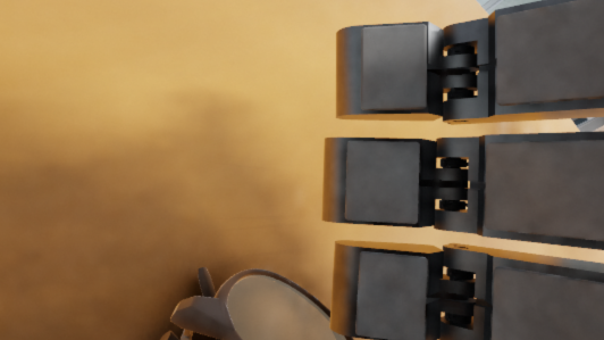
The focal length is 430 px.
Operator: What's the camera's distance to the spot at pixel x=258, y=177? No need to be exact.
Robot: 18 centimetres
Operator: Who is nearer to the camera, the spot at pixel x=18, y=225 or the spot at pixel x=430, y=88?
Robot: the spot at pixel x=18, y=225
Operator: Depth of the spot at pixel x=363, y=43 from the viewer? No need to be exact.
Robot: 13 centimetres
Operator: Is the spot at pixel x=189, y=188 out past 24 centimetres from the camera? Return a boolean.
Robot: false
